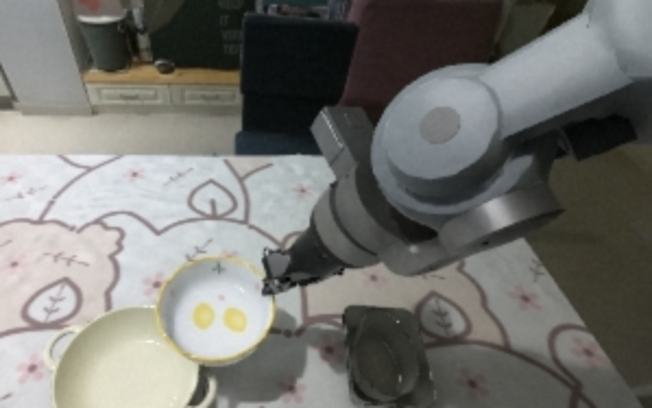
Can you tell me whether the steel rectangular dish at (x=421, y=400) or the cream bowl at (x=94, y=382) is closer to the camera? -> the cream bowl
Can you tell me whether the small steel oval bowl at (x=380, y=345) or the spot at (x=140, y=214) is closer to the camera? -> the small steel oval bowl at (x=380, y=345)
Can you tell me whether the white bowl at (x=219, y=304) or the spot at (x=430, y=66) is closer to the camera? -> the white bowl at (x=219, y=304)
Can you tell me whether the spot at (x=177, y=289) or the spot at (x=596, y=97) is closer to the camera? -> the spot at (x=596, y=97)
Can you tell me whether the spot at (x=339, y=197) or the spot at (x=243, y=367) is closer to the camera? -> the spot at (x=339, y=197)
